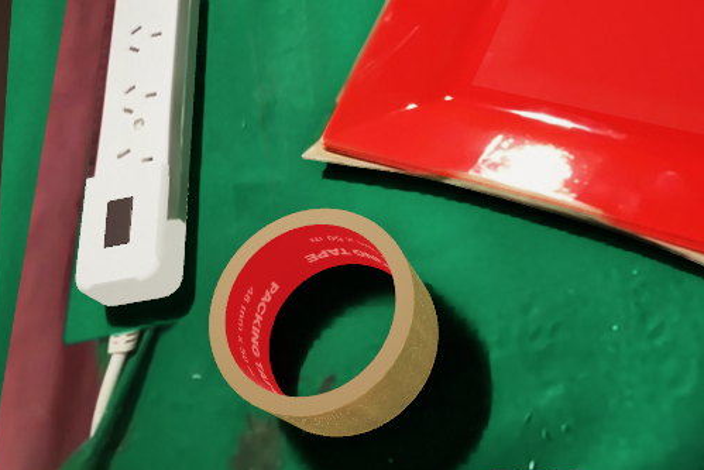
- Checking: how far is the beige tape roll from my camera right now?
- 12.8 inches
- Judging by the image, how wide do you think the beige tape roll is?
- 4.0 inches
- From this vantage point, how far off is the white power strip?
- 16.3 inches
